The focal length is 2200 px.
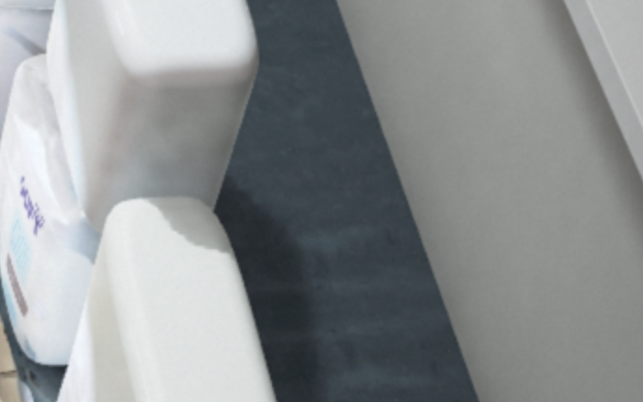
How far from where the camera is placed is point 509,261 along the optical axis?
1817 mm

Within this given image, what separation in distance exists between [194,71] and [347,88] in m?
0.580

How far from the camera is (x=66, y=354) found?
1.740 meters

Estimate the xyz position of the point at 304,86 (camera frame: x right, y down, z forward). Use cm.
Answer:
(-1.5, -10.5, 202.4)

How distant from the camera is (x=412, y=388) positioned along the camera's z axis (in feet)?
6.019

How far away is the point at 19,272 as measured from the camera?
1713 millimetres

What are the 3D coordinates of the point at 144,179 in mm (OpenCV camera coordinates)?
(-124, -15, 1537)

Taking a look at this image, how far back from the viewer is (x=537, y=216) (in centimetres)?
176.2

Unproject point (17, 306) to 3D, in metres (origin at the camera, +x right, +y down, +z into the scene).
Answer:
(-0.240, 0.083, 1.734)

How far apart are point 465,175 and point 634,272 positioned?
1.005ft

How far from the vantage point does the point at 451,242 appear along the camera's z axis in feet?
6.325

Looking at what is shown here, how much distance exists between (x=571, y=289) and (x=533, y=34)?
205 millimetres

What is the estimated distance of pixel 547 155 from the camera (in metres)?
1.739

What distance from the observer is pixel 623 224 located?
1626mm

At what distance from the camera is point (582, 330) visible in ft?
5.575

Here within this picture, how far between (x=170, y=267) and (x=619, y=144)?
0.364 meters

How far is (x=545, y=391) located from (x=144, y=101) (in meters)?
0.473

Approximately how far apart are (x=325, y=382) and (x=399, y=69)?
34.3 cm
